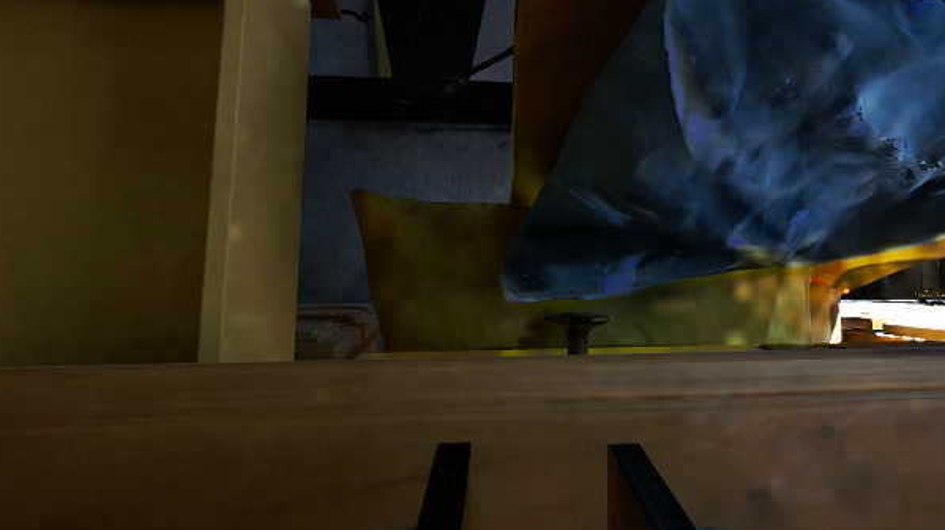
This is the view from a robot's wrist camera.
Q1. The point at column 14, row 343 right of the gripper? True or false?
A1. false

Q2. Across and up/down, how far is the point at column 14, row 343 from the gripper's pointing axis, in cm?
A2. It's 27.0 centimeters left and 1.2 centimeters down.

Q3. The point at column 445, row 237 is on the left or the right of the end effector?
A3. From what I can see, left.

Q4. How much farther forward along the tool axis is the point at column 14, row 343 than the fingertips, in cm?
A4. Approximately 17.6 centimeters.

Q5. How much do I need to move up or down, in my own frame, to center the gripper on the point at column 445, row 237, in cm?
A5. Approximately 3.8 centimeters up.

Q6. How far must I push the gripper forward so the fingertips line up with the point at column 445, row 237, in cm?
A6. Something like 31.9 centimeters.

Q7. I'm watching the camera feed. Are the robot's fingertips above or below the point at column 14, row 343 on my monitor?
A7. In the camera image, the robot's fingertips are below the point at column 14, row 343.

